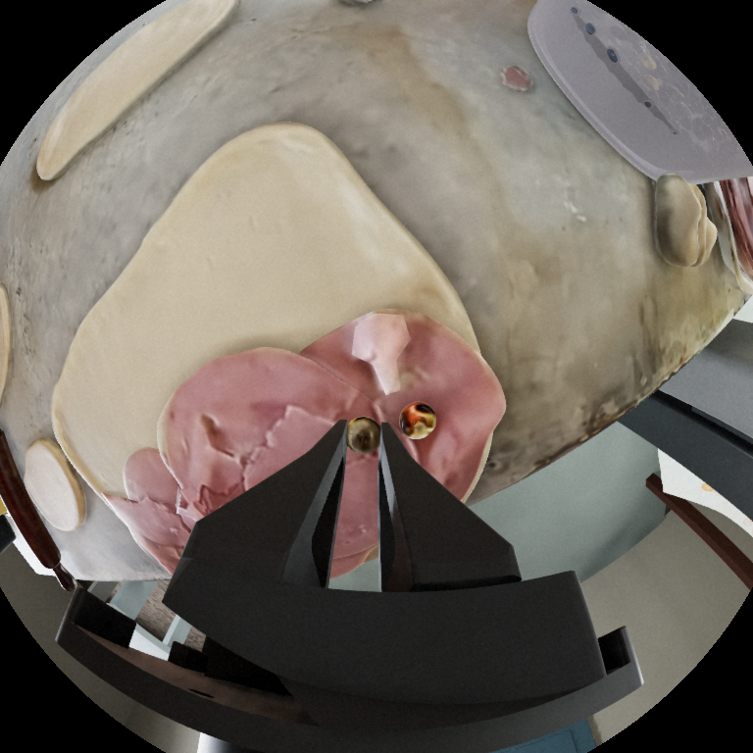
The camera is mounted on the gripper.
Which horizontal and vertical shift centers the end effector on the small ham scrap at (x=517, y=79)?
Right by 8.4 cm, then up by 17.7 cm.
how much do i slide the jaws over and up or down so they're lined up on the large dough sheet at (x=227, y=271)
Left by 6.9 cm, then up by 5.8 cm.
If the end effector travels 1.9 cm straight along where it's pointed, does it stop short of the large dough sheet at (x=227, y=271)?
Yes.
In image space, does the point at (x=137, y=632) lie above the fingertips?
No.
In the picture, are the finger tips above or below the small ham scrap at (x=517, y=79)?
Below.
